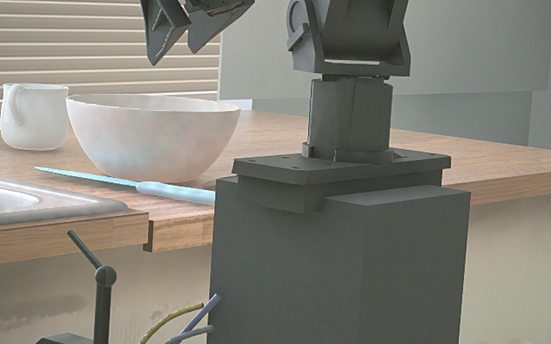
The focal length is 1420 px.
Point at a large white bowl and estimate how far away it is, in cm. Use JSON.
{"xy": [203, 131], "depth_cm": 152.2}
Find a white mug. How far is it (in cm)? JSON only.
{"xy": [29, 112], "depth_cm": 175.3}
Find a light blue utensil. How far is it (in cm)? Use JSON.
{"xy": [207, 199], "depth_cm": 141.2}
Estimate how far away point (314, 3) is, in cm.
106.4
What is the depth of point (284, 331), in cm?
104.5
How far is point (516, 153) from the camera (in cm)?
211.2
